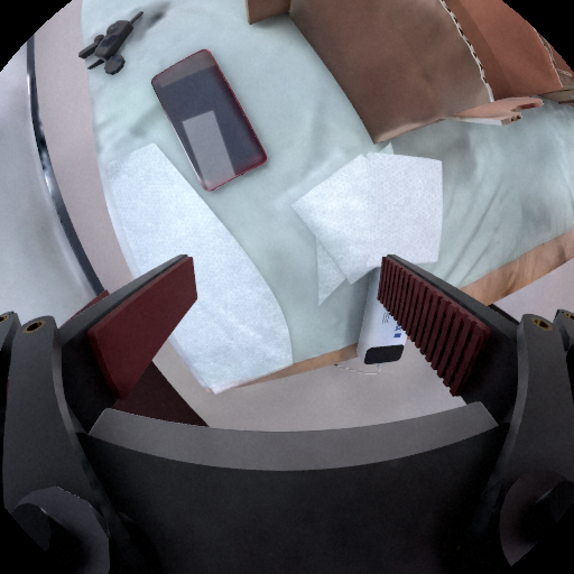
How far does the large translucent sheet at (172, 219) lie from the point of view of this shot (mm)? 256
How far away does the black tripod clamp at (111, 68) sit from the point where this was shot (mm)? 165
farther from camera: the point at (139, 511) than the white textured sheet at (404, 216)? No.
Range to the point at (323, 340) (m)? 0.341
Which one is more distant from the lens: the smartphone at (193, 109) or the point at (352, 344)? point at (352, 344)
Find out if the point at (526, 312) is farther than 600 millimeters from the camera Yes.
